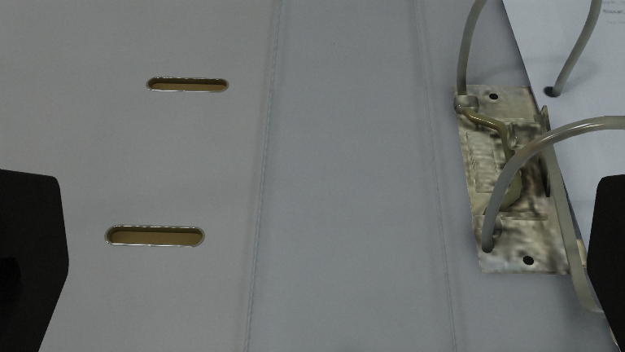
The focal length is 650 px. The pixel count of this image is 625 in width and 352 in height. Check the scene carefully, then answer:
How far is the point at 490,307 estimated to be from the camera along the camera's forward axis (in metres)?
0.22

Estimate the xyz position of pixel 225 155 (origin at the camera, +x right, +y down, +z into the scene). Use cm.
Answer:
(-3.5, -0.8, 26.7)

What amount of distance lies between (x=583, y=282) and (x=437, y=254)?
50 millimetres

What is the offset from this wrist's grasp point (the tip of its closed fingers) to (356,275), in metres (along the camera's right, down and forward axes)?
(0.013, 0.028, 0.139)

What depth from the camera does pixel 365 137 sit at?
0.894ft

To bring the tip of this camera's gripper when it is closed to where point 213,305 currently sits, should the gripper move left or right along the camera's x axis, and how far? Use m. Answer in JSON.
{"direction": "left", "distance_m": 0.036}

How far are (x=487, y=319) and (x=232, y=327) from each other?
8.6 centimetres

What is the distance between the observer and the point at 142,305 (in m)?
0.22

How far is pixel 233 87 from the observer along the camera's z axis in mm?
292

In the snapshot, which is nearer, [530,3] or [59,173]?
[59,173]

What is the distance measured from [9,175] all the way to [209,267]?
16.2 centimetres

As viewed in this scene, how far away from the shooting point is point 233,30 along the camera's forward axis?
317 millimetres

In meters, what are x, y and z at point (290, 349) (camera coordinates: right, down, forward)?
(-0.007, 0.057, 0.214)

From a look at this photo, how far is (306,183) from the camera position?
257mm

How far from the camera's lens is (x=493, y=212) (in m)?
0.22

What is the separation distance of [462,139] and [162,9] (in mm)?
163

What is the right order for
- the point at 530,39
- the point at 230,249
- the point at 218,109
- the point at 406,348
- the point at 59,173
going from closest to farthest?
the point at 406,348, the point at 230,249, the point at 59,173, the point at 218,109, the point at 530,39

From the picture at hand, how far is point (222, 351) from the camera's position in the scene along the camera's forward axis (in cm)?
21.4

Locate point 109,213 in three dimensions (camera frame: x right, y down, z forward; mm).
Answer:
(-77, 14, 248)

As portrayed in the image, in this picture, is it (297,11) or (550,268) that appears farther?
(297,11)

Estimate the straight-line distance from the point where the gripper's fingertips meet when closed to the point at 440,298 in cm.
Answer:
14.5

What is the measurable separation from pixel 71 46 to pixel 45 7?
0.04m

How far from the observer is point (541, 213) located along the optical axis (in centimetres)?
24.5

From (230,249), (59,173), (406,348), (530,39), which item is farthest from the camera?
(530,39)

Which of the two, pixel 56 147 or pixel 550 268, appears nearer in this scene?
pixel 550 268

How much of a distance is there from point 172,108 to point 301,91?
57 millimetres

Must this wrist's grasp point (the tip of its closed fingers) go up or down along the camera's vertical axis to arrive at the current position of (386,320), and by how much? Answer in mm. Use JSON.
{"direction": "down", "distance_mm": 42}
